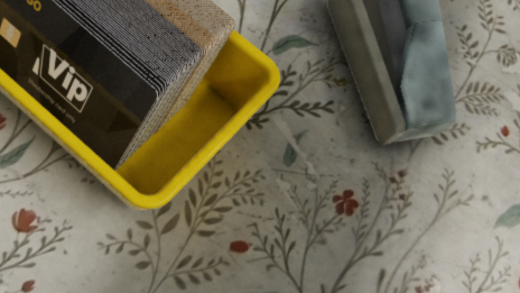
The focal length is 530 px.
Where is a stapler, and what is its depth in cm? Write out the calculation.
Location: (386, 74)
Opposite edges: (348, 63), (445, 46)
Span in pixels = sqrt((445 - 348)**2 + (63 - 46)**2) = 98 px
Actual span ~ 5.1 cm
Depth = focal length * actual span / span in pixels = 530 * 5.1 / 98 = 27.6 cm
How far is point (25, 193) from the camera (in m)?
0.25
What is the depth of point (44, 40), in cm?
23.5
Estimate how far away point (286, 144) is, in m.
0.28
